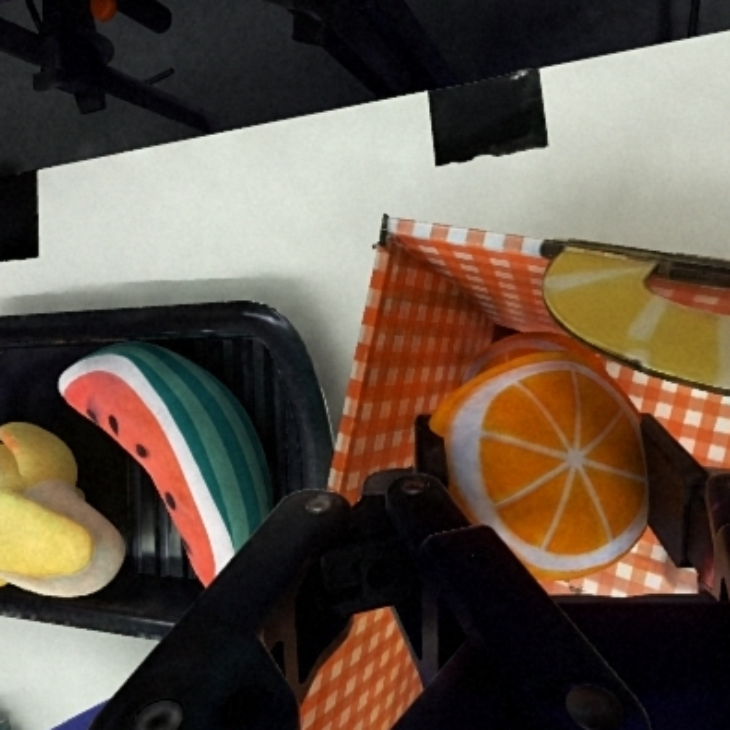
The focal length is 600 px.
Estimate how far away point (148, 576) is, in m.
0.31
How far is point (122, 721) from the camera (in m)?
0.07
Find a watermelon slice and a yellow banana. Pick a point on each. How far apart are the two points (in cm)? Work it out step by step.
Watermelon slice: at (150, 415), depth: about 25.4 cm
Yellow banana: at (30, 515), depth: about 26.3 cm
Gap in the image plane: about 7.2 cm
Depth gap = 26.3 - 25.4 = 0.9 cm
Distance = sqrt(gap in the image plane^2 + depth gap^2) = sqrt(7.2^2 + 0.9^2) = 7.3 cm
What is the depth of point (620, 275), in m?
0.14
